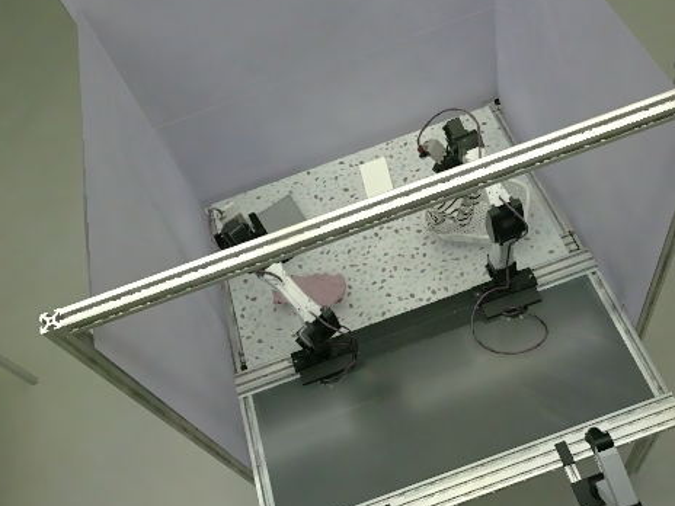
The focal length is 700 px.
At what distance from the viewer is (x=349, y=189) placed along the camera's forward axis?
2536 millimetres

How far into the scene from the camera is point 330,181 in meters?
2.576

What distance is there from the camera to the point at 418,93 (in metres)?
2.483

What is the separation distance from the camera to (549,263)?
7.240 feet

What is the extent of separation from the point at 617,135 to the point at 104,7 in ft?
4.595

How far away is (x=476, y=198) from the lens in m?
2.143

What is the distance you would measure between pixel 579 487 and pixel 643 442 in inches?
19.09

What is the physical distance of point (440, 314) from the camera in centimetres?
219.3

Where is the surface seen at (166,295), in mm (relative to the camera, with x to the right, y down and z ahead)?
(-309, 78, 1279)

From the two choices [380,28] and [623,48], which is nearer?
[623,48]

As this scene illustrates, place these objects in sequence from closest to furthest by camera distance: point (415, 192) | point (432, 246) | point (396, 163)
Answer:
point (415, 192) < point (432, 246) < point (396, 163)

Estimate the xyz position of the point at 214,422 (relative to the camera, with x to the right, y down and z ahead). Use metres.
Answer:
(-0.326, 0.451, 1.873)

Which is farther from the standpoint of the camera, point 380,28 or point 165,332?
point 380,28

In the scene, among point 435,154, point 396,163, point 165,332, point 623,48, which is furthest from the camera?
point 396,163

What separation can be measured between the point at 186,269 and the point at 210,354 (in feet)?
2.781

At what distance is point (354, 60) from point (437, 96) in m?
0.390

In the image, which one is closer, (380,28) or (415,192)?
(415,192)

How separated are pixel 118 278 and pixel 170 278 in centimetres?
32.2

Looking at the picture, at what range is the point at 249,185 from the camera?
2.629m

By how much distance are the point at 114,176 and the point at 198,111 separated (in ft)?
2.037

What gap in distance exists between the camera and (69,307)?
127.6 centimetres

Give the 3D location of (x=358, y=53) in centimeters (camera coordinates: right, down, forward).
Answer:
(6.9, -65.2, 226.7)

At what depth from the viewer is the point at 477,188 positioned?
4.105ft
